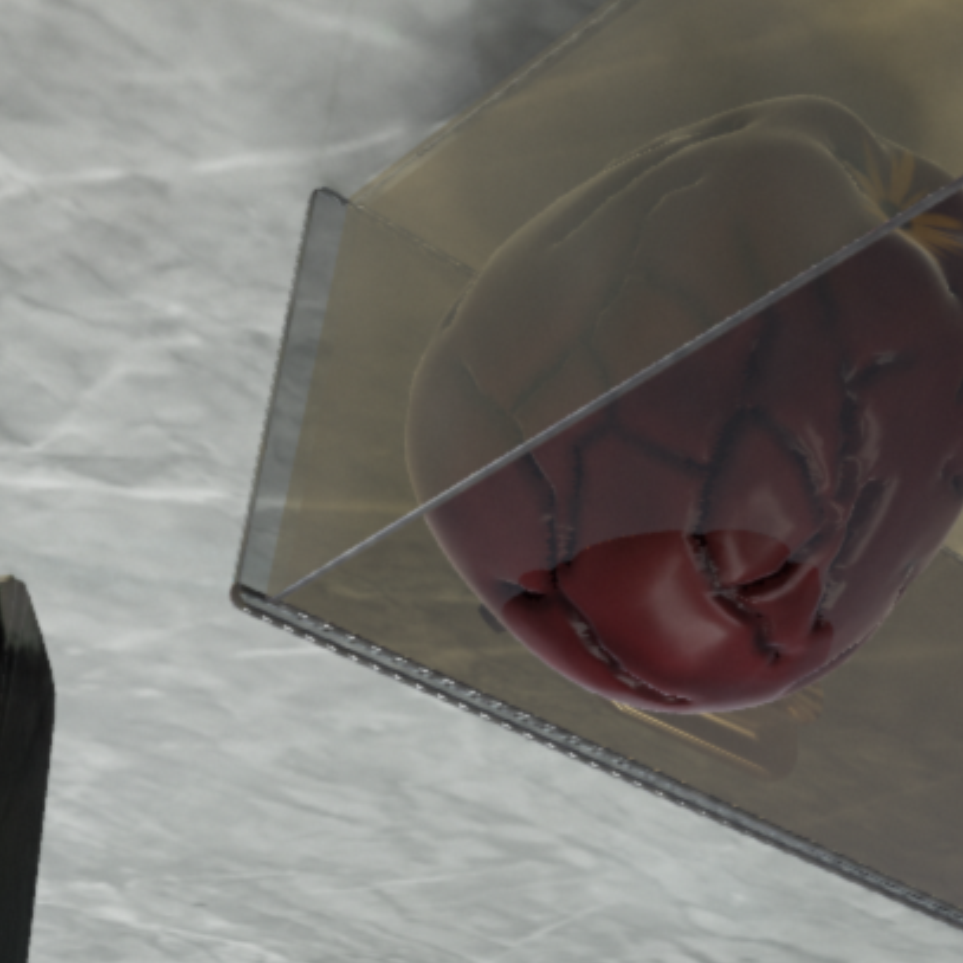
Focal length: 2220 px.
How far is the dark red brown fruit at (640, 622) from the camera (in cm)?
24.7
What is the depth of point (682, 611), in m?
0.236
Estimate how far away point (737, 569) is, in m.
0.234
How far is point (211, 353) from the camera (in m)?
0.310
